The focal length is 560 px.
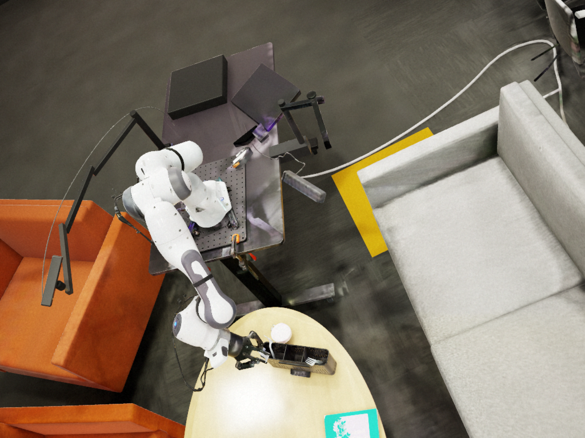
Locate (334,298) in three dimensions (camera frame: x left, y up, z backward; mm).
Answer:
(-211, -401, -2823)

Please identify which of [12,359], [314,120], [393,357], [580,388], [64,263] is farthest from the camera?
[314,120]

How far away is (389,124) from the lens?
3.30 metres

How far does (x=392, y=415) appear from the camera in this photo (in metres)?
2.43

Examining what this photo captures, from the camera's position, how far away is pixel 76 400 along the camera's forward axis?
3.04 metres

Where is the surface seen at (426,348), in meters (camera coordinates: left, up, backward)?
(-0.604, -0.586, -2.530)

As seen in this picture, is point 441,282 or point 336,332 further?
point 336,332

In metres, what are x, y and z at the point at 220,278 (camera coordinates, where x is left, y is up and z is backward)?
(0.403, -0.333, -3.134)

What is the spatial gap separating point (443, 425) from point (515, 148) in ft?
3.84

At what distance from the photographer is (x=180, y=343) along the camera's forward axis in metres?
3.00

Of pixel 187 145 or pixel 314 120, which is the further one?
pixel 314 120

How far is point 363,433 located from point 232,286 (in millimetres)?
1364

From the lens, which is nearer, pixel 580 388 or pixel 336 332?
pixel 580 388

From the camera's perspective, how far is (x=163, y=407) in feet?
9.30

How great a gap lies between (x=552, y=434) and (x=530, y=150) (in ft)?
3.22

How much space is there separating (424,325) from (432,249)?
1.064 ft

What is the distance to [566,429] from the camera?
70.48 inches

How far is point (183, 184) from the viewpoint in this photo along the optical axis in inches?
67.32

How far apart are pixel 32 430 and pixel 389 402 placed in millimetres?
1547

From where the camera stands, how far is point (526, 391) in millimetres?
1885

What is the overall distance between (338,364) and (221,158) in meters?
1.06

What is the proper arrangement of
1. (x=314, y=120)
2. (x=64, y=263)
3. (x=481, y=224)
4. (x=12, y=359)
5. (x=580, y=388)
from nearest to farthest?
(x=580, y=388), (x=64, y=263), (x=481, y=224), (x=12, y=359), (x=314, y=120)

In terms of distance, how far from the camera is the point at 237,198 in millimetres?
2359
